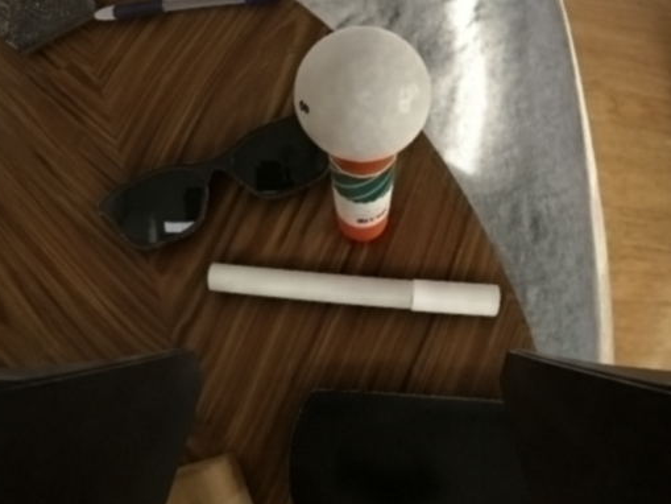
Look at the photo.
Checking the black glasses case @ (390,486) against the black sunglasses @ (278,172), the one with less depth is the black glasses case.
From where the picture was taken, the mesh pen cup @ (53,31) is about 31.6 cm away.
Of the white marker @ (331,288) and the white ball @ (351,108), the one with the larger depth is the white marker.
